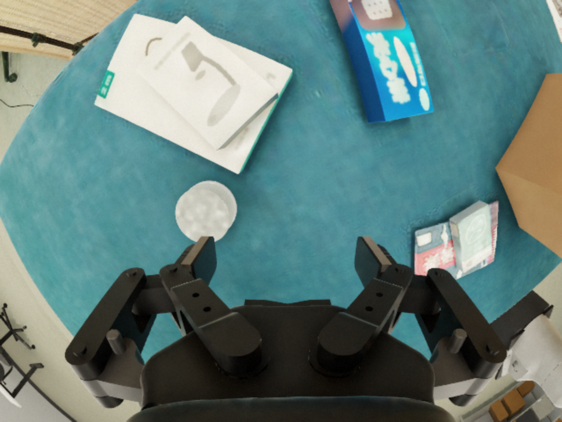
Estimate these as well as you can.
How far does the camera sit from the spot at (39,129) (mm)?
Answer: 235 mm.
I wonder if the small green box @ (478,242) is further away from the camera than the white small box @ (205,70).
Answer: Yes.
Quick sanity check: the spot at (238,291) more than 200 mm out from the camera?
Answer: Yes.
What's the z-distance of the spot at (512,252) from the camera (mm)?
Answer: 284 mm.
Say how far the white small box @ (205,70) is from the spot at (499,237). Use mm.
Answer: 430 mm.
